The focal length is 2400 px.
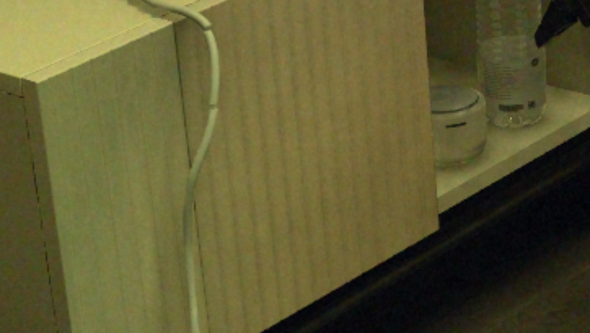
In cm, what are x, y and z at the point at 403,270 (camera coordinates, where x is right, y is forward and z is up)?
(9.8, 216.9, -9.3)

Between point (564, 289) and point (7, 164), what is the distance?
2.323 ft

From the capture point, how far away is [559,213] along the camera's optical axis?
2.509 metres

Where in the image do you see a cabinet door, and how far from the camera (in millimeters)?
[344,131], 2060 millimeters

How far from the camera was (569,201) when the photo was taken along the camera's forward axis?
2532 mm

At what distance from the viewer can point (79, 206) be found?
1.844 meters

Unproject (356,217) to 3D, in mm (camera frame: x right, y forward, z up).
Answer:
(53, 2097, -45)

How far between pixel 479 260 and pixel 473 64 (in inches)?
8.32

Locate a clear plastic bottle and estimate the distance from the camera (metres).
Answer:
(522,75), 2.309 metres

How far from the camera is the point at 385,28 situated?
2070 millimetres

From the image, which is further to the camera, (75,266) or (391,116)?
(391,116)

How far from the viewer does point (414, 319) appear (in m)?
2.322

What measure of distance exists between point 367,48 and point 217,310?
26.3 centimetres

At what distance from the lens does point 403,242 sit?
7.067ft

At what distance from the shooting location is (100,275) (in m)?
1.877

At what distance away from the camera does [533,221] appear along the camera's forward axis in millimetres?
2497

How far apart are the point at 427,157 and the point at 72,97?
44.6 cm
